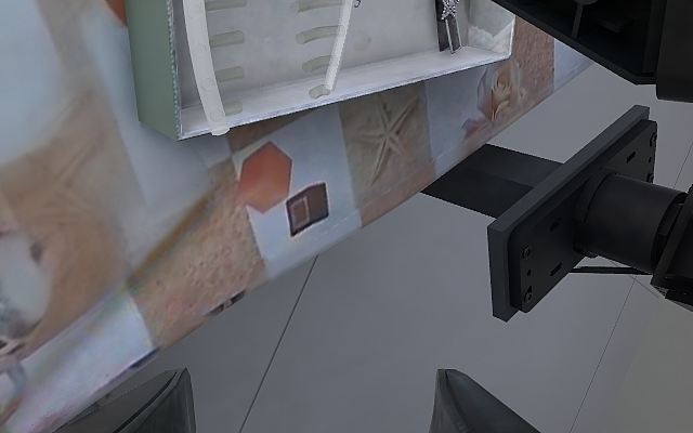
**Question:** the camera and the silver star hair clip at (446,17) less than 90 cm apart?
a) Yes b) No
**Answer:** a

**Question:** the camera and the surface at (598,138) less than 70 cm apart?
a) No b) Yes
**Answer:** b

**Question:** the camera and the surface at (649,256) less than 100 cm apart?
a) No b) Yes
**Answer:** b

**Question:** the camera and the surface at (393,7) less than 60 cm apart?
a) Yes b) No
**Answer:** a

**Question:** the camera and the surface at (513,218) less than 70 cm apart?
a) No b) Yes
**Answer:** b

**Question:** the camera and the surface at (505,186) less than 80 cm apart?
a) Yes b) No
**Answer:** a

